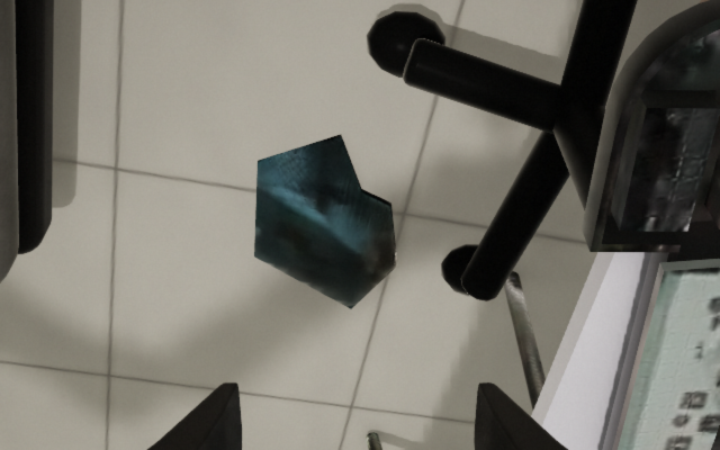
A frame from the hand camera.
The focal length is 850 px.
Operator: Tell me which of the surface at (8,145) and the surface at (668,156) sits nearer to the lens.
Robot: The surface at (668,156)
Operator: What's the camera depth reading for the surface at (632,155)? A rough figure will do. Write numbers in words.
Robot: Thirty centimetres
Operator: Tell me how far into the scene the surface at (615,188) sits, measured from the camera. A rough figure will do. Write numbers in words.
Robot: Thirty-two centimetres
